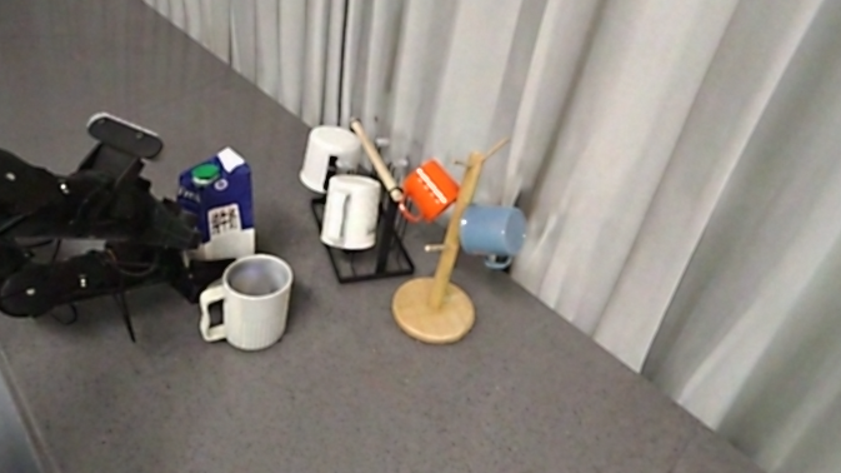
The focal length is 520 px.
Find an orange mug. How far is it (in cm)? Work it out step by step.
Location: (436, 185)
Endpoints: (405, 214), (448, 173)
Span in the image = sqrt((448 - 405)^2 + (214 - 173)^2) = 59 px
Actual span ≈ 8.4 cm
Depth = focal length * actual span / span in the image = 520 * 8.4 / 59 = 74.0 cm
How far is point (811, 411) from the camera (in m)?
0.701
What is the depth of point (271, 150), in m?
1.123
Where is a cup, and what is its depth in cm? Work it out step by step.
Location: (245, 310)
Endpoints: (238, 346), (250, 256)
Span in the image = sqrt((250 - 238)^2 + (346 - 256)^2) = 91 px
Actual span ≈ 11.7 cm
Depth = focal length * actual span / span in the image = 520 * 11.7 / 91 = 66.9 cm
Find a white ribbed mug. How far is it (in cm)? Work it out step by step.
Location: (349, 218)
Endpoints: (347, 247), (354, 176)
Span in the image = sqrt((354 - 347)^2 + (247 - 176)^2) = 71 px
Actual span ≈ 11.2 cm
Depth = focal length * actual span / span in the image = 520 * 11.2 / 71 = 82.0 cm
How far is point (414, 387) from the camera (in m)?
0.707
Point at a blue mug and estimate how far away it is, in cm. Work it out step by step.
Location: (489, 220)
Endpoints: (459, 231), (524, 240)
Span in the image = sqrt((524 - 459)^2 + (240 - 231)^2) = 66 px
Actual span ≈ 9.1 cm
Depth = focal length * actual span / span in the image = 520 * 9.1 / 66 = 71.7 cm
